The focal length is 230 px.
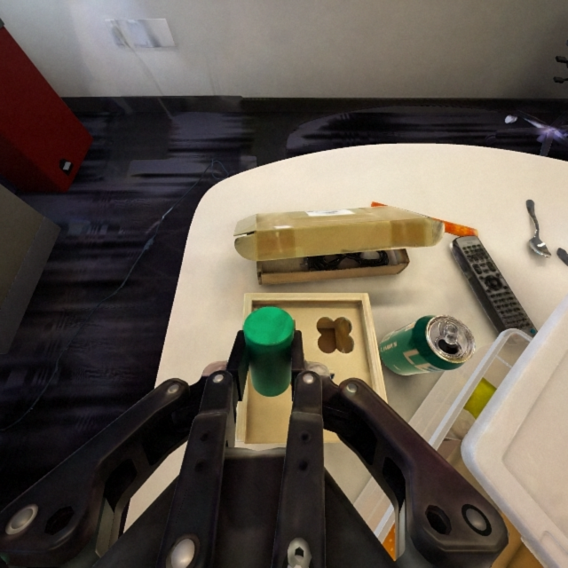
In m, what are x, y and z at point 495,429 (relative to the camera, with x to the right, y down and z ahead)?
(0.194, 0.133, 0.210)

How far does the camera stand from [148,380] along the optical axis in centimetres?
102.0

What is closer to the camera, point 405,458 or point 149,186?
point 405,458

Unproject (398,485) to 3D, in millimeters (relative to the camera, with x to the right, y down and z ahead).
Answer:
(41, 73, 83)

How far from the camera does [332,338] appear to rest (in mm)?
360

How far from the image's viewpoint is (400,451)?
0.075 m

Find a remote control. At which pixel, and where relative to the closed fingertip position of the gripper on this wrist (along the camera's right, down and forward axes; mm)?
(469,259), offset (347, -82, 266)

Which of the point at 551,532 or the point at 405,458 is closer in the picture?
the point at 405,458

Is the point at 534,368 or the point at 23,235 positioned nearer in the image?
the point at 534,368

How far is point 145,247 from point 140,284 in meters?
0.224

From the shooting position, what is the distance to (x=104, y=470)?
73 millimetres

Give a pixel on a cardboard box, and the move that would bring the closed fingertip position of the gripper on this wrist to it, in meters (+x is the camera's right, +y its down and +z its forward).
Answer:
(390, 229), offset (0.159, -0.115, 0.172)

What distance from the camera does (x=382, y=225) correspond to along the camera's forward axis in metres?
0.322

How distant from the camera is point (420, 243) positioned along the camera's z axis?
1.068 feet

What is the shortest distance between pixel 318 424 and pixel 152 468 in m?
0.070

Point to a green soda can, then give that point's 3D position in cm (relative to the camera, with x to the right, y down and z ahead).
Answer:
(416, 346), at (15.5, 7.3, 26.7)

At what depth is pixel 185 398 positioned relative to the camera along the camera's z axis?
0.323ft

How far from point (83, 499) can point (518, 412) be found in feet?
1.067

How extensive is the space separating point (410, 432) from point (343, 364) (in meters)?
0.155

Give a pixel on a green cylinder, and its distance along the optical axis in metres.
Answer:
(271, 343), 0.122 metres

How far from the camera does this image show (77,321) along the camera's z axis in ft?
3.666

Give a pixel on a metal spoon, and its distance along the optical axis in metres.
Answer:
(542, 249), 0.453 metres
